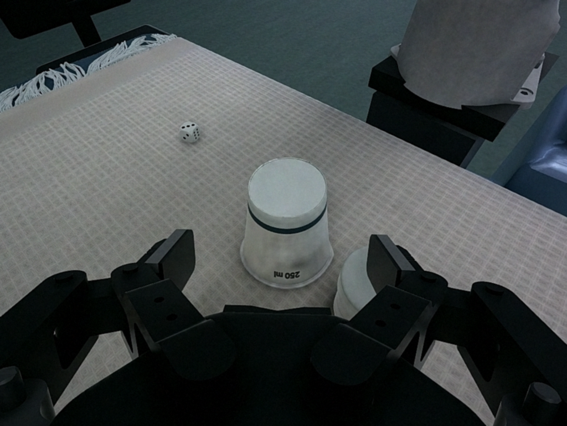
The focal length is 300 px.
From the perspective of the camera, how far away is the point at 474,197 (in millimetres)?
296

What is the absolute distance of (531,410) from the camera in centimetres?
6.2

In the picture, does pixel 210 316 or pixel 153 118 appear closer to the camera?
pixel 210 316

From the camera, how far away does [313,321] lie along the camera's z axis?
0.08 metres

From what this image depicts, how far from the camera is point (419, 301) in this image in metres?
0.08

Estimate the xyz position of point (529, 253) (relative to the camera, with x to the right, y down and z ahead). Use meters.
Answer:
(0.210, 0.035, 0.259)

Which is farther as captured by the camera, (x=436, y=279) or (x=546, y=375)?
(x=436, y=279)

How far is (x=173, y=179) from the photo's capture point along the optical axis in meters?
0.31

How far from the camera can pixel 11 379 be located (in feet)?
0.20

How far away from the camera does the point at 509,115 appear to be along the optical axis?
13.21 inches

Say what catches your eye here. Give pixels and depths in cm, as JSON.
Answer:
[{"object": "white cup", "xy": [283, 203], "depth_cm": 18.5}]

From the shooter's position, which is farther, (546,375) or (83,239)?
(83,239)

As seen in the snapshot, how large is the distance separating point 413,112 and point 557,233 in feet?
0.66

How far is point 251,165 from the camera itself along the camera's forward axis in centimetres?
32.3

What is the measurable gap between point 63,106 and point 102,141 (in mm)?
100

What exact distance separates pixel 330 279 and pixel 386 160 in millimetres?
156

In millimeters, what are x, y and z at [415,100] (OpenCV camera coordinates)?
(166, -142, 382)

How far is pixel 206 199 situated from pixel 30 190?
0.18 meters
